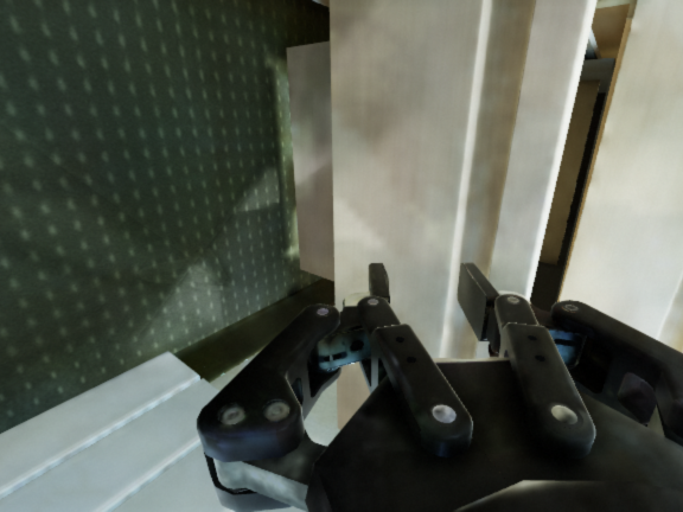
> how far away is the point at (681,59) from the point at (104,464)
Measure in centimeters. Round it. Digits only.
58
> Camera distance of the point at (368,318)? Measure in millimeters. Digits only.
114
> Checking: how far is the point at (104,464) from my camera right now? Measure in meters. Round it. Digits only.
0.28
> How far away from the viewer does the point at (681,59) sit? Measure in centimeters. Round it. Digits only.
27
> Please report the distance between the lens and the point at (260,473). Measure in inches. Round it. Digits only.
3
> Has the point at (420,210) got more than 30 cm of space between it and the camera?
Nope
